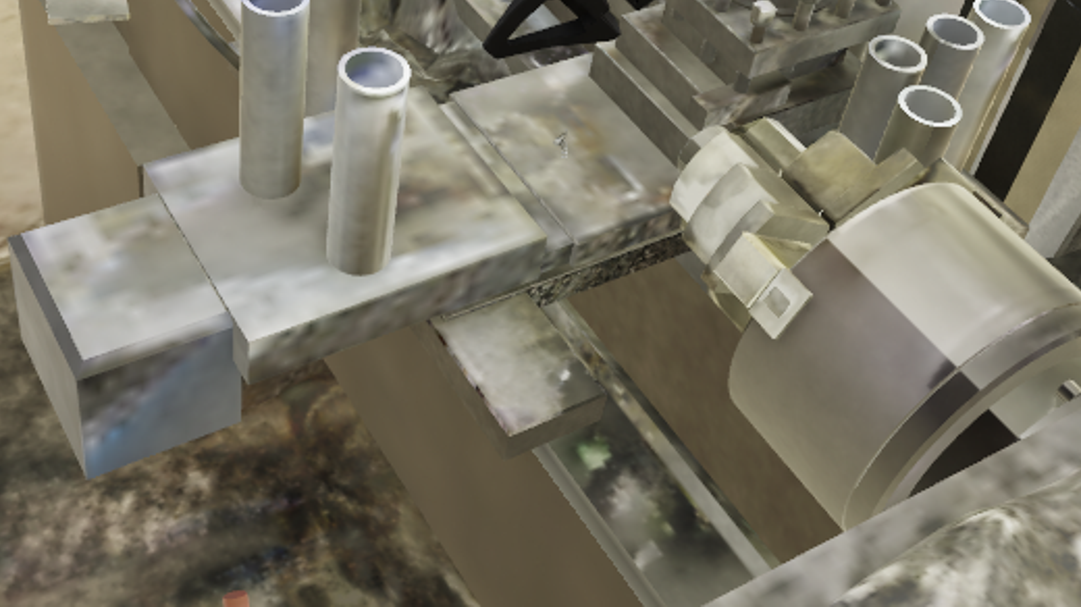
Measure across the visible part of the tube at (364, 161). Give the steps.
Actual span ≈ 4.5 cm
Edge pixels: (332, 159), (401, 164)
Span in the image = √((401 − 332)² + (164 − 159)²) = 69 px
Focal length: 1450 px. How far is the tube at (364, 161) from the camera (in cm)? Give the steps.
Distance = focal length × actual span / span in the image = 1450 × 4.5 / 69 = 94.6 cm
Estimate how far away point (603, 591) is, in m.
1.028
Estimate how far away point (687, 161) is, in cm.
101.2
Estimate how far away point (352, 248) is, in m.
0.988
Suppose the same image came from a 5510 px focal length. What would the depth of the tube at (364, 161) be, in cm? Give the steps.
Distance = focal length × actual span / span in the image = 5510 × 4.5 / 69 = 359.3 cm
